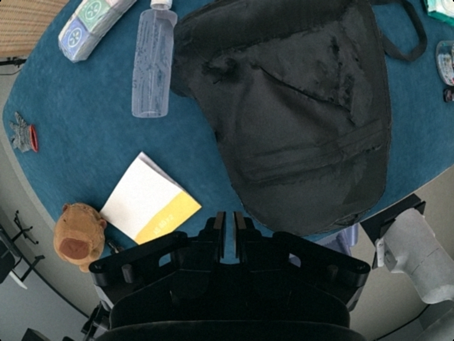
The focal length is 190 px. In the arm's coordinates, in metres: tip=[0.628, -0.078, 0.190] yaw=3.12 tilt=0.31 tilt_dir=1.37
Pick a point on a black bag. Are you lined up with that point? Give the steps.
Black bag: at (268, 113)
Where the gripper would land: (234, 163)
Error right in the picture ≈ 0.042 m
Error up in the picture ≈ 0.069 m
Picture right, in the arm's axes = (cos(yaw), sin(yaw)) = (cos(3.12), sin(3.12)) = (-1.000, 0.022)
Picture up, in the arm's axes = (-sin(yaw), cos(yaw)) = (-0.022, -1.000)
Move = error right · picture right + error up · picture up = 0.042 · (-1.000, 0.022) + 0.069 · (-0.022, -1.000) = (-0.044, -0.068) m
New position = tip + move = (0.628, -0.078) + (-0.044, -0.068) = (0.584, -0.146) m
Length of the move = √((-0.044)² + (-0.068)²) = 0.081 m
Lined up (within 0.02 m)? 0.081 ≥ 0.02, so no
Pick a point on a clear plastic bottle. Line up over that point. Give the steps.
Clear plastic bottle: at (154, 89)
Where the gripper would land: (234, 163)
Error right in the picture ≈ -0.106 m
Error up in the picture ≈ 0.102 m
Picture right, in the arm's axes = (cos(yaw), sin(yaw)) = (cos(3.12), sin(3.12)) = (-1.000, 0.022)
Picture up, in the arm's axes = (-sin(yaw), cos(yaw)) = (-0.022, -1.000)
Move = error right · picture right + error up · picture up = -0.106 · (-1.000, 0.022) + 0.102 · (-0.022, -1.000) = (0.104, -0.104) m
New position = tip + move = (0.628, -0.078) + (0.104, -0.104) = (0.732, -0.182) m
Length of the move = √(0.104² + (-0.104)²) = 0.147 m
Lined up before moving (within 0.02 m)? 0.147 ≥ 0.02, so no
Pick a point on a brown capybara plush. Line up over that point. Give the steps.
Brown capybara plush: at (80, 219)
Where the gripper would land: (234, 163)
Error right in the picture ≈ -0.313 m
Error up in the picture ≈ -0.121 m
Picture right, in the arm's axes = (cos(yaw), sin(yaw)) = (cos(3.12), sin(3.12)) = (-1.000, 0.022)
Picture up, in the arm's axes = (-sin(yaw), cos(yaw)) = (-0.022, -1.000)
Move = error right · picture right + error up · picture up = -0.313 · (-1.000, 0.022) + (-0.121) · (-0.022, -1.000) = (0.316, 0.114) m
New position = tip + move = (0.628, -0.078) + (0.316, 0.114) = (0.944, 0.036) m
Length of the move = √(0.316² + 0.114²) = 0.336 m
Lined up before moving (within 0.02 m)? 0.336 ≥ 0.02, so no
